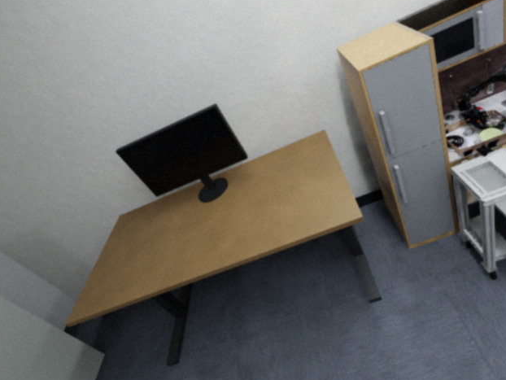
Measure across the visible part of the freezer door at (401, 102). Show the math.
Real size ≈ 26.5 cm
Edges: (372, 111), (435, 93)
Apparent size = √((435 - 372)² + (111 - 93)²) = 66 px
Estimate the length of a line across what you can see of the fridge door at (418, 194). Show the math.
Real size ≈ 26.3 cm
Edges: (397, 200), (448, 186)
Apparent size = √((448 - 397)² + (200 - 186)²) = 53 px
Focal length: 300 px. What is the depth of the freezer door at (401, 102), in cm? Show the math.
Distance from the camera = focal length · real size / apparent size = 300 · 26.5 / 66 = 120.5 cm
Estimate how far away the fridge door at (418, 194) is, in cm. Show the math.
Distance from the camera = focal length · real size / apparent size = 300 · 26.3 / 53 = 148.9 cm
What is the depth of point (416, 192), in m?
1.571
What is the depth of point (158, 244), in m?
1.643
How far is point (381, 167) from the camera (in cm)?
158.9
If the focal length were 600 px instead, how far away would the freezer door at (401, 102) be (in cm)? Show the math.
Distance from the camera = focal length · real size / apparent size = 600 · 26.5 / 66 = 240.9 cm
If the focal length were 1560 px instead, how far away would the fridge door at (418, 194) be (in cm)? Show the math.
Distance from the camera = focal length · real size / apparent size = 1560 · 26.3 / 53 = 774.1 cm
